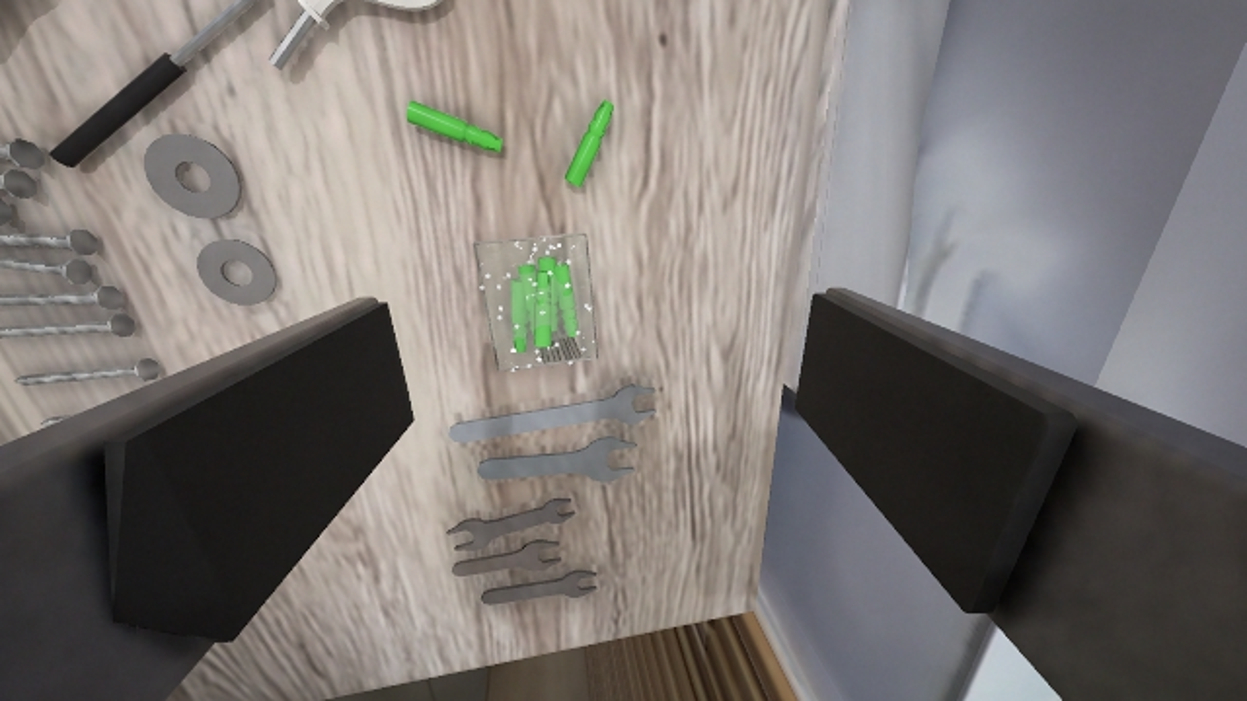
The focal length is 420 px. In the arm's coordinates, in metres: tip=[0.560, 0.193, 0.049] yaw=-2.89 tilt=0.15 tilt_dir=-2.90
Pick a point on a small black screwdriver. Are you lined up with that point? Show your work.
Small black screwdriver: at (100, 131)
Where the gripper would land: (579, 285)
Offset right in the picture ≈ -0.133 m
Offset up in the picture ≈ 0.051 m
Picture right, in the arm's axes = (cos(yaw), sin(yaw)) = (cos(-2.89), sin(-2.89)) = (-0.969, -0.249)
Picture up, in the arm's axes = (-sin(yaw), cos(yaw)) = (0.249, -0.969)
Move = offset right × picture right + offset up × picture up = -0.133 × (-0.969, -0.249) + 0.051 × (0.249, -0.969) = (0.142, -0.016) m
Target = tip + move = (0.560, 0.193) + (0.142, -0.016) = (0.702, 0.177) m
Length of the move = √(0.142² + (-0.016)²) = 0.143 m
Lined up (within 0.02 m)? 0.143 ≥ 0.02, so no
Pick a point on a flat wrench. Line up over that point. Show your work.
Flat wrench: at (550, 466)
Where the gripper would land: (579, 285)
Offset right in the picture ≈ -0.017 m
Offset up in the picture ≈ -0.081 m
Picture right, in the arm's axes = (cos(yaw), sin(yaw)) = (cos(-2.89), sin(-2.89)) = (-0.969, -0.249)
Picture up, in the arm's axes = (-sin(yaw), cos(yaw)) = (0.249, -0.969)
Move = offset right × picture right + offset up × picture up = -0.017 × (-0.969, -0.249) + (-0.081) × (0.249, -0.969) = (-0.004, 0.083) m
Target = tip + move = (0.560, 0.193) + (-0.004, 0.083) = (0.556, 0.276) m
Length of the move = √((-0.004)² + 0.083²) = 0.083 m
Lined up before moving (within 0.02 m)? 0.083 ≥ 0.02, so no
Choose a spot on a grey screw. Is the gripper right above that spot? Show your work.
Grey screw: at (73, 267)
Where the gripper would land: (579, 285)
Offset right in the picture ≈ -0.153 m
Offset up in the picture ≈ 0.014 m
Picture right, in the arm's axes = (cos(yaw), sin(yaw)) = (cos(-2.89), sin(-2.89)) = (-0.969, -0.249)
Picture up, in the arm's axes = (-sin(yaw), cos(yaw)) = (0.249, -0.969)
Move = offset right × picture right + offset up × picture up = -0.153 × (-0.969, -0.249) + 0.014 × (0.249, -0.969) = (0.152, 0.025) m
Target = tip + move = (0.560, 0.193) + (0.152, 0.025) = (0.712, 0.218) m
Length of the move = √(0.152² + 0.025²) = 0.154 m
Lined up (within 0.02 m)? 0.154 ≥ 0.02, so no
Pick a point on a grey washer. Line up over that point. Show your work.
Grey washer: at (254, 259)
Where the gripper would land: (579, 285)
Offset right in the picture ≈ -0.107 m
Offset up in the picture ≈ 0.013 m
Picture right, in the arm's axes = (cos(yaw), sin(yaw)) = (cos(-2.89), sin(-2.89)) = (-0.969, -0.249)
Picture up, in the arm's axes = (-sin(yaw), cos(yaw)) = (0.249, -0.969)
Move = offset right × picture right + offset up × picture up = -0.107 × (-0.969, -0.249) + 0.013 × (0.249, -0.969) = (0.107, 0.014) m
Target = tip + move = (0.560, 0.193) + (0.107, 0.014) = (0.667, 0.207) m
Length of the move = √(0.107² + 0.014²) = 0.108 m
Lined up before moving (within 0.02 m)? 0.108 ≥ 0.02, so no
